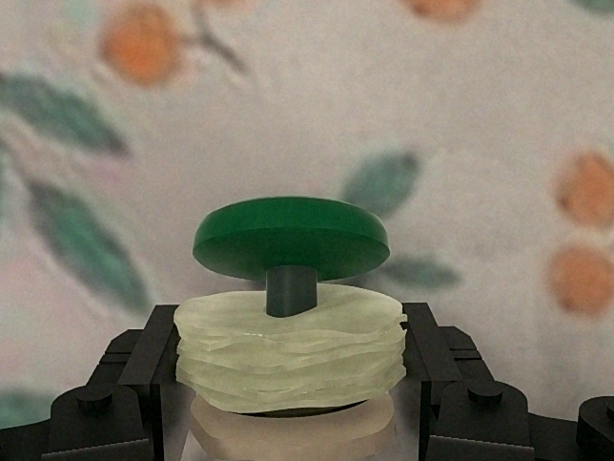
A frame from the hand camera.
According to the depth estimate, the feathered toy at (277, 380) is 0.126 meters from the camera.
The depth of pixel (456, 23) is 0.206 meters.
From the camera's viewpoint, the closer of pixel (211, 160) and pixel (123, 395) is pixel (123, 395).
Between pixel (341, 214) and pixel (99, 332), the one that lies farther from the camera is pixel (99, 332).
